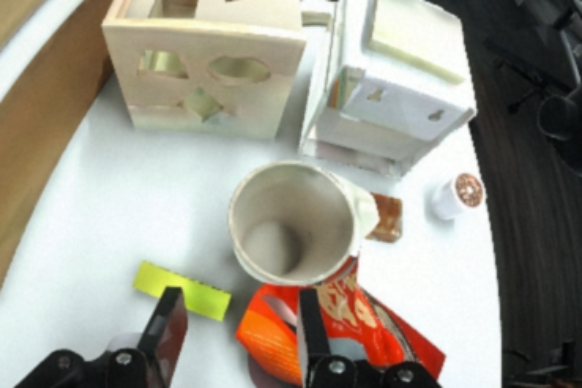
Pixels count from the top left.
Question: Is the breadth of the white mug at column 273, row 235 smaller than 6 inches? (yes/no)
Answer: yes

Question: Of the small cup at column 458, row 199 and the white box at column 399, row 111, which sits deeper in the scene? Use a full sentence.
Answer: As for the small cup at column 458, row 199 and the white box at column 399, row 111, the farther away is the small cup.

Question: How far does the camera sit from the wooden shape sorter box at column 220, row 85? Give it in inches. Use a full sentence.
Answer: Judging by eye, the wooden shape sorter box at column 220, row 85 is 10.5 inches from the camera.

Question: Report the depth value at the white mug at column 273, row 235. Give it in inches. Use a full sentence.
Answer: The camera sees the white mug at column 273, row 235 at a depth of 12.0 inches.

